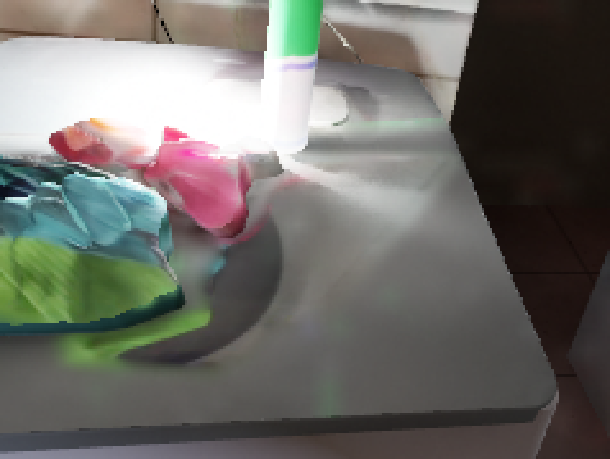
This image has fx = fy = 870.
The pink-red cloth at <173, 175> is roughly 10.4 cm across.
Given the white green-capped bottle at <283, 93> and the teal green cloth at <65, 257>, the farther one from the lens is the white green-capped bottle.
